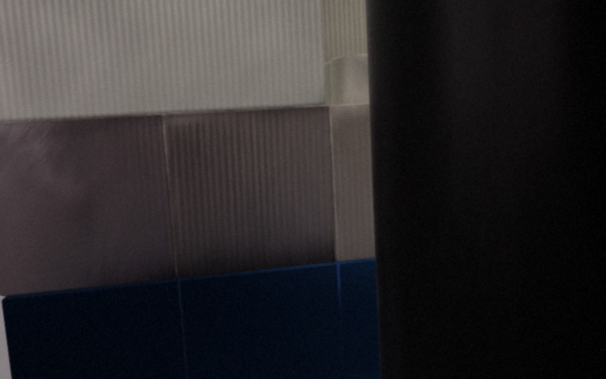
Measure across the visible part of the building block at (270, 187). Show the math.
Physical size ~ 14.9 cm
Opposite edges: (170, 196), (331, 182)
Size in the image = sqrt((331 - 170)**2 + (196 - 182)**2) = 162 px
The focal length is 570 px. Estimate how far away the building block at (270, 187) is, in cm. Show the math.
Depth = focal length * physical size / size in the image = 570 * 14.9 / 162 = 52.4 cm
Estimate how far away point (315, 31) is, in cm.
51.7
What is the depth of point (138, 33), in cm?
48.7
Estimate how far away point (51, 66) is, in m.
0.476
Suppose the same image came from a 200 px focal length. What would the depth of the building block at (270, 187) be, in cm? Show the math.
Depth = focal length * physical size / size in the image = 200 * 14.9 / 162 = 18.4 cm
